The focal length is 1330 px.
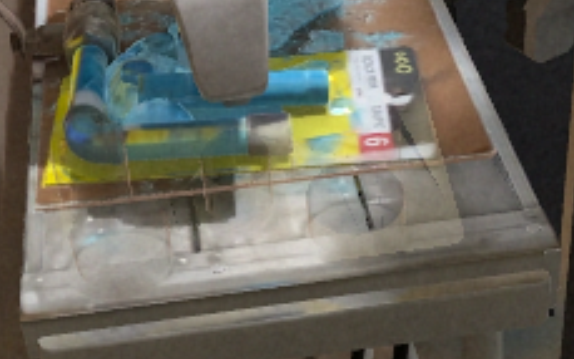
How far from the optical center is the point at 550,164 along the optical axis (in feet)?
5.334

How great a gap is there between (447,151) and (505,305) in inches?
4.44

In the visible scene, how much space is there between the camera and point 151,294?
0.693 metres

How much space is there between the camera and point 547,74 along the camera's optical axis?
1.552 m

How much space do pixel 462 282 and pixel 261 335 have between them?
11.0cm

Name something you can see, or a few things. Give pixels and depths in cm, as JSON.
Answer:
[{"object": "yellow package card", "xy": [324, 126], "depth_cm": 75.9}, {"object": "metal ball valve", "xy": [86, 21], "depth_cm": 86.4}]

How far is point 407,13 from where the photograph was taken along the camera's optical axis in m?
0.921

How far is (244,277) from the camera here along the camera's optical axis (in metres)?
0.701

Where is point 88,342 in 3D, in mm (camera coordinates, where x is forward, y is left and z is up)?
(686, 103, -84)

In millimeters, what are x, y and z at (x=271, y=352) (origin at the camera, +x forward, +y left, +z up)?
(706, 8, -92)

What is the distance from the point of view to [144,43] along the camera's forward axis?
0.855 metres

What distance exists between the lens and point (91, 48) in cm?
85.1

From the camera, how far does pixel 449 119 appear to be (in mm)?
810

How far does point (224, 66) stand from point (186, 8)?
0.119 feet
